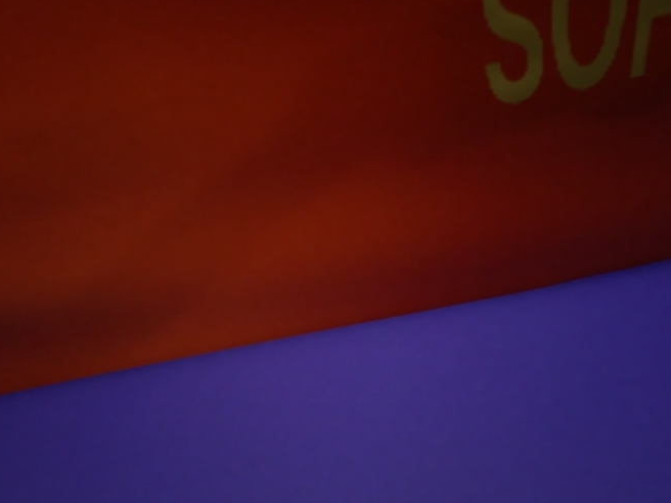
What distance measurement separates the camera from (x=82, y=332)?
2.002 ft

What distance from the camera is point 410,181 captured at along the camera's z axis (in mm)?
488

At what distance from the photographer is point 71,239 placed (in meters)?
0.508

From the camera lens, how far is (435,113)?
437mm

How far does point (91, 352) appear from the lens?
64.0 cm

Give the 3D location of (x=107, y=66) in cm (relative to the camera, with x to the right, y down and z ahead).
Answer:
(-11.1, -9.0, 39.2)

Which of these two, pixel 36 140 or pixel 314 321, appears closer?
pixel 36 140

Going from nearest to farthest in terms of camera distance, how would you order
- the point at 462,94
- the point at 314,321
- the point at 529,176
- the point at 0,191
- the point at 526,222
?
the point at 462,94 < the point at 0,191 < the point at 529,176 < the point at 526,222 < the point at 314,321

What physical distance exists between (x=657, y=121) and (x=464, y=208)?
0.406ft

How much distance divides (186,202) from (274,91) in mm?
108

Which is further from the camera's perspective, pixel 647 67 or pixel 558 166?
pixel 558 166

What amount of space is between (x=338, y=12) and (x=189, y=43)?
0.238 ft

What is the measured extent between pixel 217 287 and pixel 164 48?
22.2 centimetres

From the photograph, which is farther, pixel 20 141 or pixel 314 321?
pixel 314 321

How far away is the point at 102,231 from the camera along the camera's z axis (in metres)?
0.504

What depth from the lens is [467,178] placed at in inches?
19.27

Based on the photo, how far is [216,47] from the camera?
38.8 cm

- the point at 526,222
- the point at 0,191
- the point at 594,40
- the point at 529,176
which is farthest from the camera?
the point at 526,222

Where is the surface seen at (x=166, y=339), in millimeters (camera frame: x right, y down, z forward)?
(-134, 70, 635)

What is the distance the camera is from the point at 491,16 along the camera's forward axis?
1.257ft

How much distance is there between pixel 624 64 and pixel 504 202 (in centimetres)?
12.5

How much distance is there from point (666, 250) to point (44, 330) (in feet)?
1.530

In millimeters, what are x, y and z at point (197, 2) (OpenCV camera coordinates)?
(-62, -113, 365)
